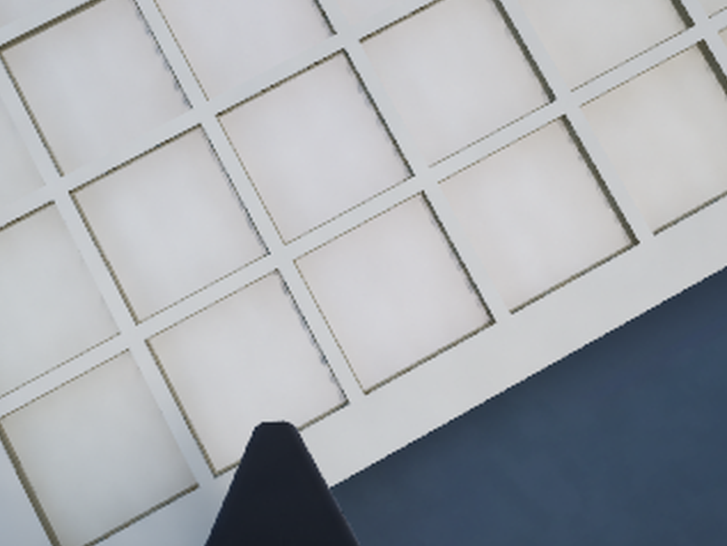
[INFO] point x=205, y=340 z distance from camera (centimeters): 15.0
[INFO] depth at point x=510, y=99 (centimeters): 15.6
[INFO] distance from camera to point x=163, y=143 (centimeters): 14.8
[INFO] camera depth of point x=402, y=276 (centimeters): 15.4
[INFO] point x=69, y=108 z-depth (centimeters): 14.6
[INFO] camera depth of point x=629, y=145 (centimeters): 15.9
